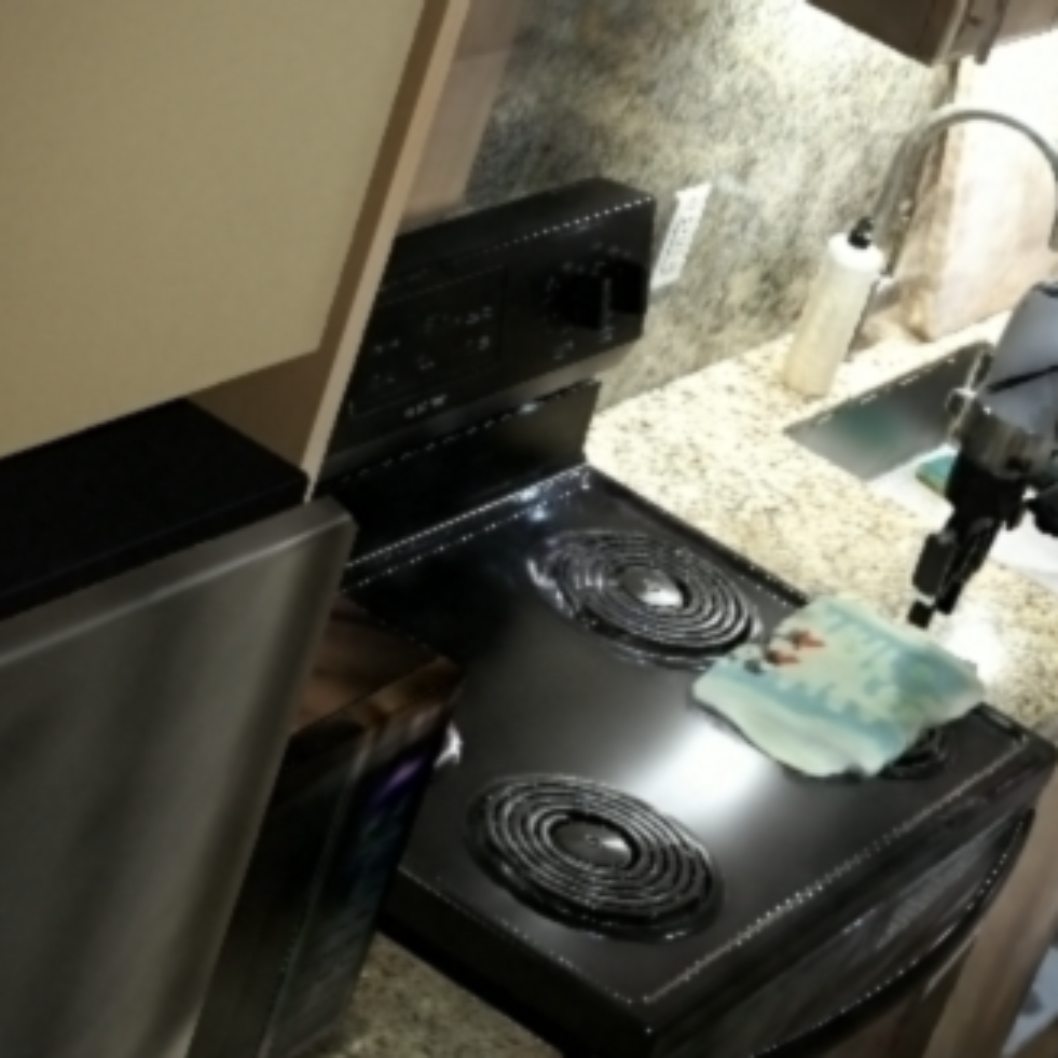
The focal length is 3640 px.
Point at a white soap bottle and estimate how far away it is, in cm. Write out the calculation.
Position in the image: (846, 276)
Endpoints: (801, 391), (856, 249)
Apparent size = √((856 - 801)² + (391 - 249)²) = 152 px
True size ≈ 17.7 cm
Depth = focal length × true size / apparent size = 3640 × 17.7 / 152 = 423.9 cm
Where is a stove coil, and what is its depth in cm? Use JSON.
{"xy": [645, 613], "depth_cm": 335.5}
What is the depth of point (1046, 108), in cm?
438.7
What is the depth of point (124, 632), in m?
1.603
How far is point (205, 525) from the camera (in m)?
1.693
